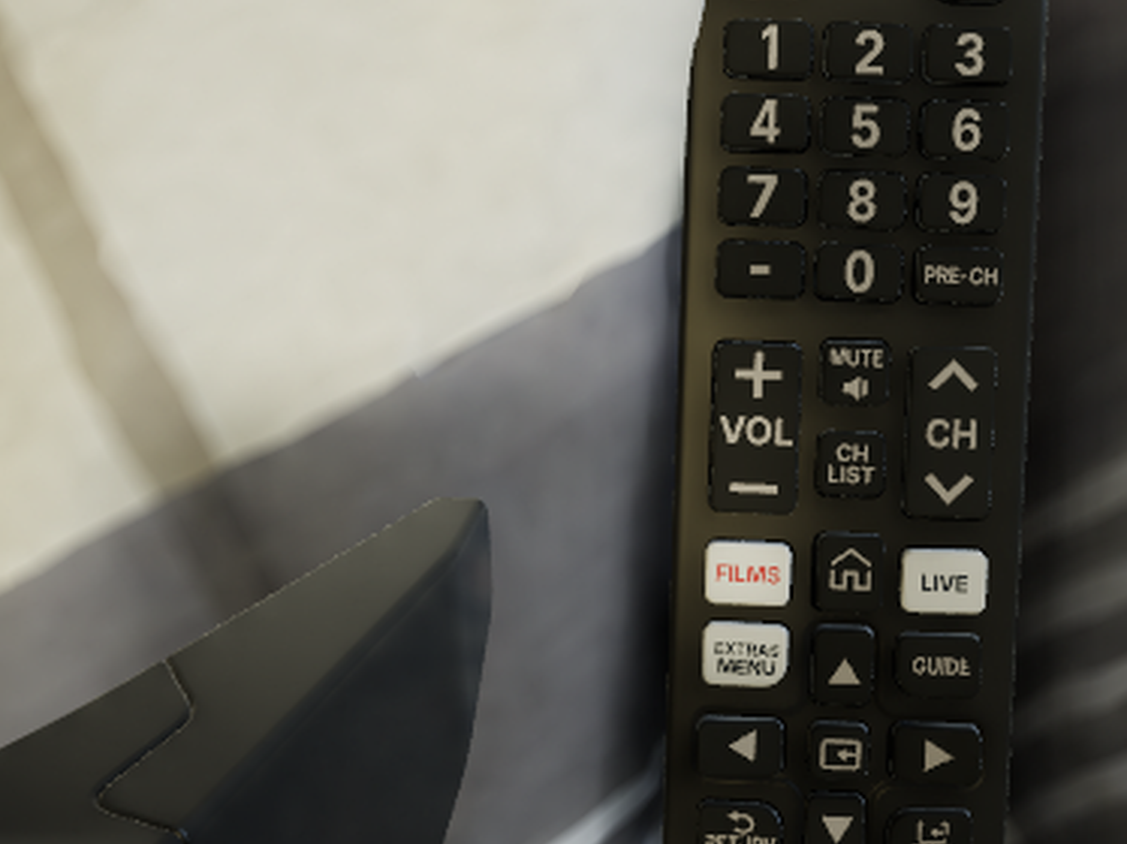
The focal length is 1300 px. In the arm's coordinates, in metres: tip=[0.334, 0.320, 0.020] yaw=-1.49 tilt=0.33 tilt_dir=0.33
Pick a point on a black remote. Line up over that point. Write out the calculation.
Black remote: pixel (818, 64)
Going straight down, the gripper lands at: (827, 478)
Offset right in the image ≈ -0.002 m
Offset up in the image ≈ 0.049 m
Image right, in the arm's axes = (cos(yaw), sin(yaw)) = (cos(-1.49), sin(-1.49)) = (0.081, -0.997)
Image up, in the arm's axes = (-sin(yaw), cos(yaw)) = (0.997, 0.081)
Move = offset right × image right + offset up × image up = -0.002 × (0.081, -0.997) + 0.049 × (0.997, 0.081) = (0.049, 0.006) m
Target = tip + move = (0.334, 0.320) + (0.049, 0.006) = (0.383, 0.326) m
Length of the move = √(0.049² + 0.006²) = 0.049 m
Already lined up (within 0.02 m)? 0.049 ≥ 0.02, so no
